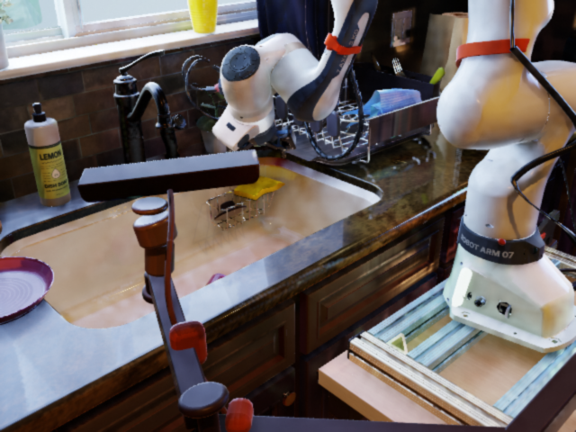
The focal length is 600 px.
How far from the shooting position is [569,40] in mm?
1995

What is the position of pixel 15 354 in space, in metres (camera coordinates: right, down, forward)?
(-0.380, 0.193, 0.837)

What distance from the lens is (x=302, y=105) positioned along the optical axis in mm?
1056

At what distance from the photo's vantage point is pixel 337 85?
1061 mm

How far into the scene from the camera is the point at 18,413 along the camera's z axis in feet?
2.425

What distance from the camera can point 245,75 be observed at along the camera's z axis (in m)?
1.033

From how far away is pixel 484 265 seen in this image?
36.55 inches

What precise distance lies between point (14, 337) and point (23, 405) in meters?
0.148

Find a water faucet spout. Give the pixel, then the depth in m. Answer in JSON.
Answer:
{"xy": [157, 90], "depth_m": 1.092}

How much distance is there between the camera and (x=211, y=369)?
95.6cm

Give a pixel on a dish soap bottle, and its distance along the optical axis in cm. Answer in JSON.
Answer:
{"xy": [39, 136], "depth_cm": 117.4}

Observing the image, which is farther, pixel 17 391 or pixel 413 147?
pixel 413 147

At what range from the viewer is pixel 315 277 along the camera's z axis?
103.7cm

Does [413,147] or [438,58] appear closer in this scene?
[413,147]

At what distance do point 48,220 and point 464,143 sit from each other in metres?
0.821

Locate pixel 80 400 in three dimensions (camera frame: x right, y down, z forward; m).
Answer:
(-0.266, 0.236, 0.771)

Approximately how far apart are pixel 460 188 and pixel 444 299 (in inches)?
15.04

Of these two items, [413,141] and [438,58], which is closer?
[413,141]

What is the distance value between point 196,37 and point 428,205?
2.251ft
